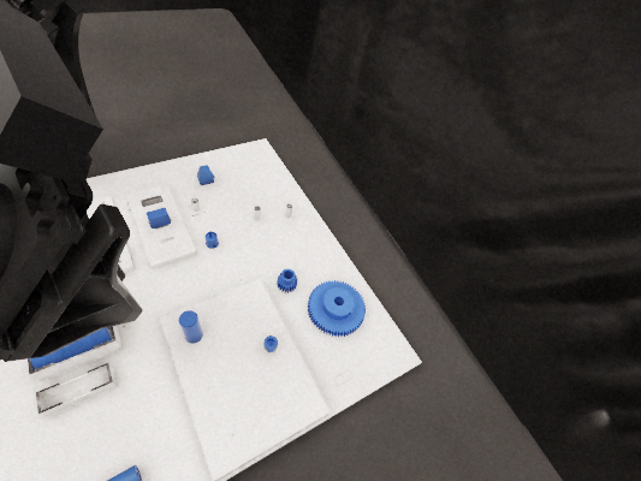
Judging by eye, the blue peg at x=191, y=319 is 30.9 centimetres from the camera.
The distance from the camera to the large blue gear at x=342, y=313 is 36.6 centimetres.
The picture puts the point at x=154, y=459 at a depth of 28.5 centimetres.
Seen from the camera, the point at x=46, y=385 lies at a depth of 30.5 centimetres.
Subtracting the depth of the point at x=107, y=224 from that of the point at x=187, y=471 gives 11.3 centimetres.
